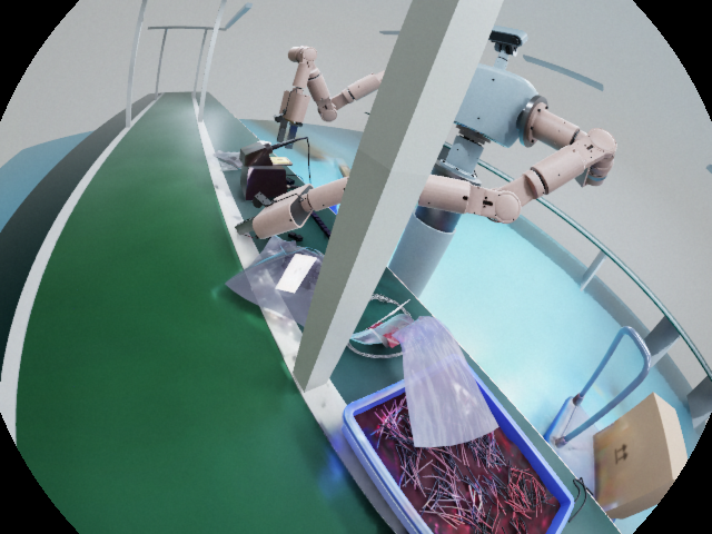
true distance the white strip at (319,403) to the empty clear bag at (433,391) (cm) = 16.1
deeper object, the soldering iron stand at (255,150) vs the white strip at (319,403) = soldering iron stand
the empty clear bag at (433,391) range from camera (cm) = 31.1
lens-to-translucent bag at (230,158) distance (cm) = 90.1
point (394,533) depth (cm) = 21.2
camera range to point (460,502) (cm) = 22.6
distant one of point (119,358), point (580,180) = point (580,180)
